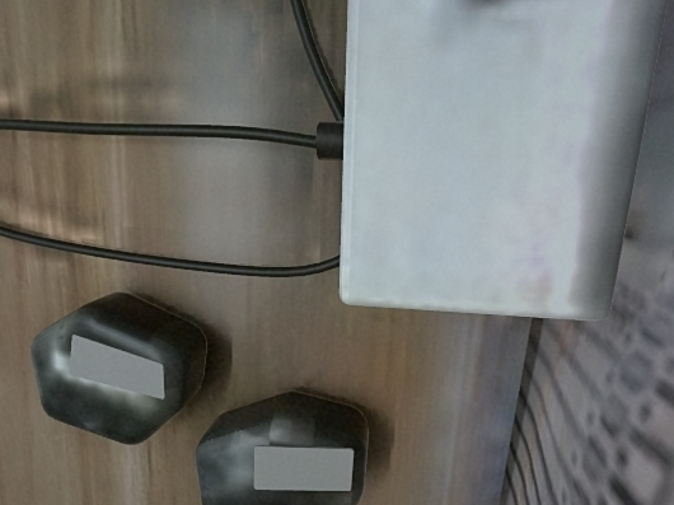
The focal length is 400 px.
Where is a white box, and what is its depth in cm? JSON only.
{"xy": [513, 73], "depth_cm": 9.5}
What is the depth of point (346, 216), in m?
0.108
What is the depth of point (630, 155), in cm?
9.5
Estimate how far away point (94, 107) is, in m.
0.164
